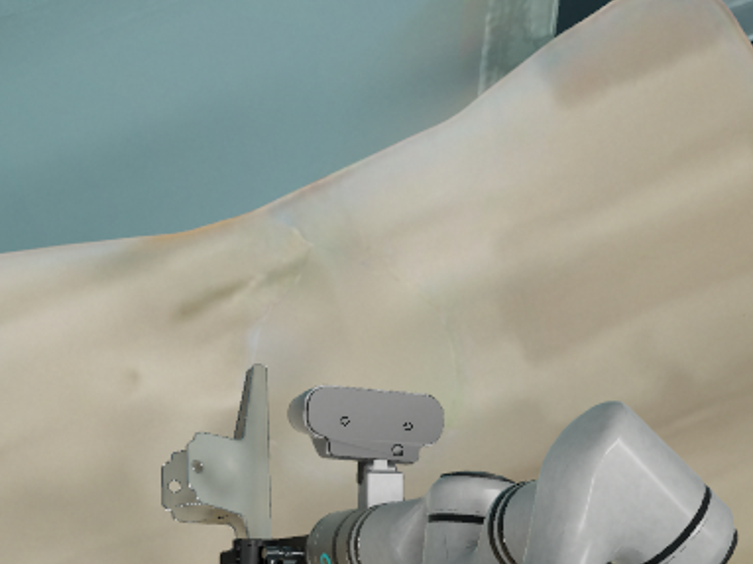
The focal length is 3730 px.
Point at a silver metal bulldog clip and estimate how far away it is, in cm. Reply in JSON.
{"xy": [225, 472], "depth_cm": 257.2}
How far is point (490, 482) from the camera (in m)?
2.26
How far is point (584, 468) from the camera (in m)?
2.04
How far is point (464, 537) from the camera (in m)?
2.25
